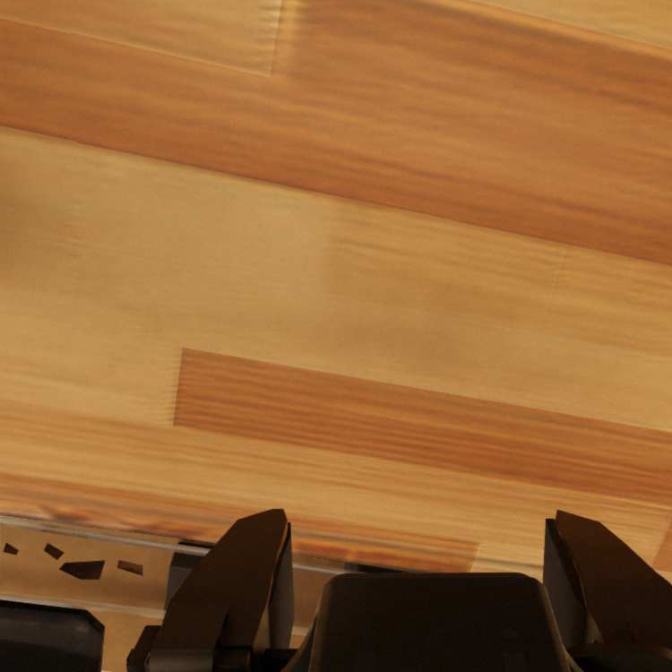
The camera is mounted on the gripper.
(1) Is the spot at (192, 287) further left than the gripper is? Reply YES or NO.
Solution: YES
(2) If I wanted my jaws lined up with the spot at (70, 421), how far would I slide sideways in cm?
Solution: 11.5 centimetres left.
(3) The gripper must shift which way to line up with the spot at (468, 486), left or right?
Solution: Easy: right.
